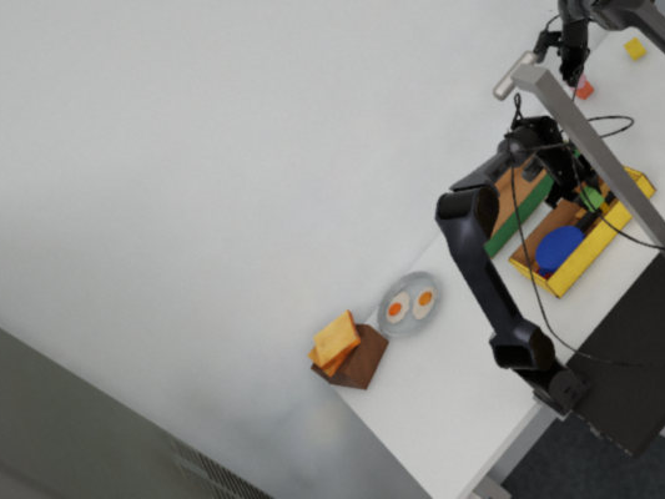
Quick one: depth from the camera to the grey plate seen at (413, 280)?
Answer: ~6.9 feet
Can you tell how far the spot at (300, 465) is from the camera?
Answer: ~7.2 feet
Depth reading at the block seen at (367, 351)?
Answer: ~6.5 feet
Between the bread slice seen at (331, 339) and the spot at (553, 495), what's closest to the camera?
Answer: the bread slice seen at (331, 339)
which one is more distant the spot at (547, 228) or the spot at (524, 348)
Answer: the spot at (547, 228)
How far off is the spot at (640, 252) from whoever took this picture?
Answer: ~5.5 feet
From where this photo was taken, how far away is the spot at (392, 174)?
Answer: ~6.7 feet
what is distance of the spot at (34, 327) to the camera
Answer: ~5.9 feet
